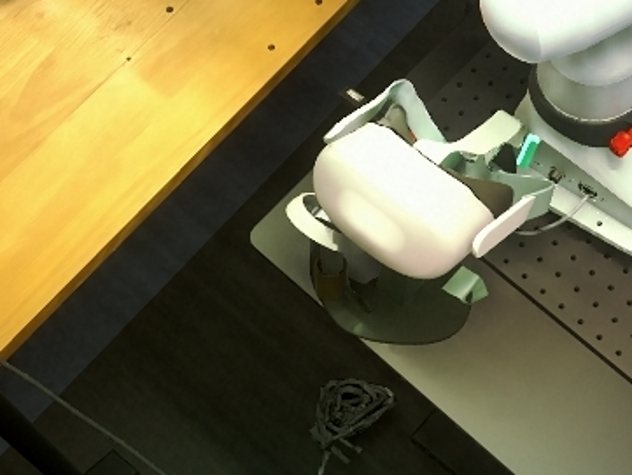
What distance separates the surface at (419, 384) from the camera?
Answer:
1.43 metres
What distance separates the white vr headset near (435, 218) from the camera?
Answer:
1.25 metres
What distance separates the surface at (585, 302) from the camera?
Answer:
1.44 metres
What distance separates the surface at (151, 207) from the camera?
Answer:
1.52 metres
What distance separates the surface at (508, 79) from the camera?
Answer:
1.54 metres
What distance separates the surface at (28, 198) from the camera?
Answer:
1.52 metres
Tell which is farther away: the surface at (366, 397) or the surface at (358, 106).
Answer:
the surface at (366, 397)
